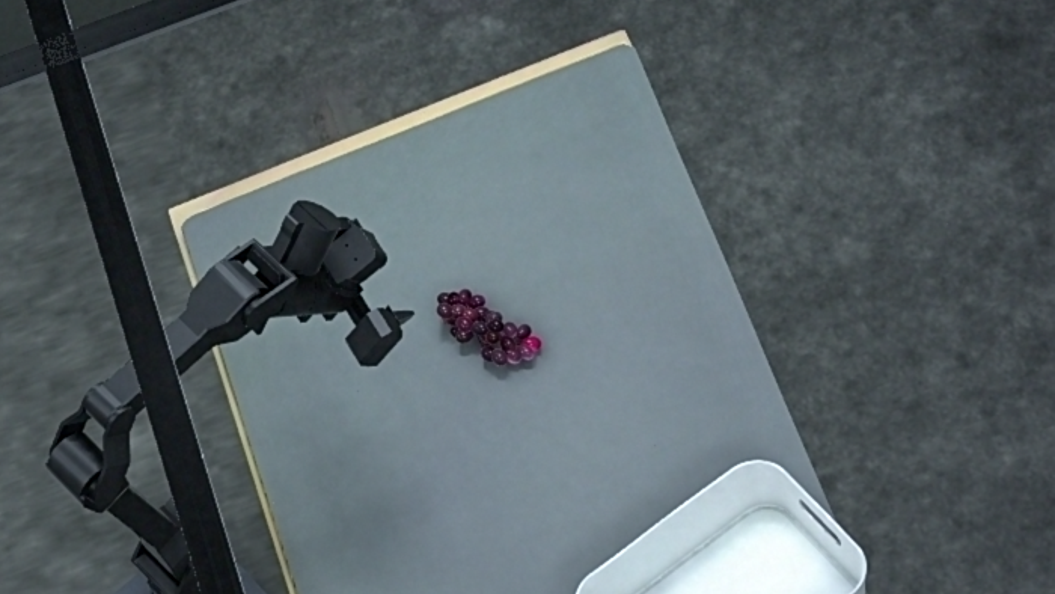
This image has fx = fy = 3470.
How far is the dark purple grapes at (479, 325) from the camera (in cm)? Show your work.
Actual size ≈ 13.8 cm
Edge pixels: (437, 298), (531, 358)
Size in pixels = sqrt((531 - 437)^2 + (358 - 298)^2) = 112 px
Depth = focal length * actual size / size in pixels = 3470 * 13.8 / 112 = 427.6 cm
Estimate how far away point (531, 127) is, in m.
4.30
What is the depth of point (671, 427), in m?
4.05
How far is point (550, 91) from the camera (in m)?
4.32
